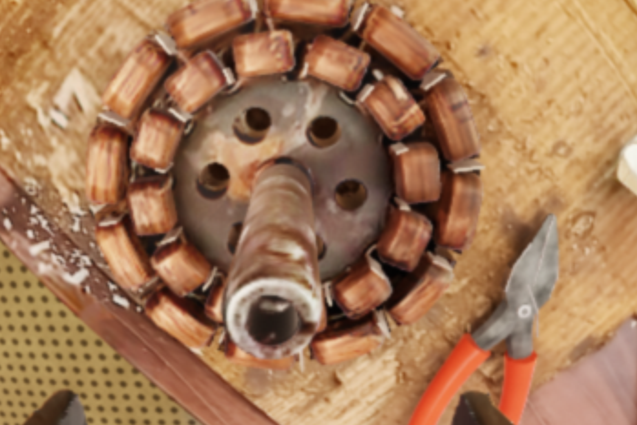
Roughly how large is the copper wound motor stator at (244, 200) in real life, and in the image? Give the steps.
Actual size ≈ 12.6 cm
Opposite edges: (119, 284), (444, 67)
Apparent size = √((444 - 119)² + (284 - 67)²) = 391 px
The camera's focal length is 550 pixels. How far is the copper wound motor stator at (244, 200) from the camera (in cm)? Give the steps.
Depth = focal length · actual size / apparent size = 550 · 12.6 / 391 = 17.7 cm
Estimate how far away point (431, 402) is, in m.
0.233
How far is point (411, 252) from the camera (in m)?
0.167
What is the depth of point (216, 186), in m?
0.182
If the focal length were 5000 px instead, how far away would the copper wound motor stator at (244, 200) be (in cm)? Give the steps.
Depth = focal length · actual size / apparent size = 5000 · 12.6 / 391 = 161.1 cm
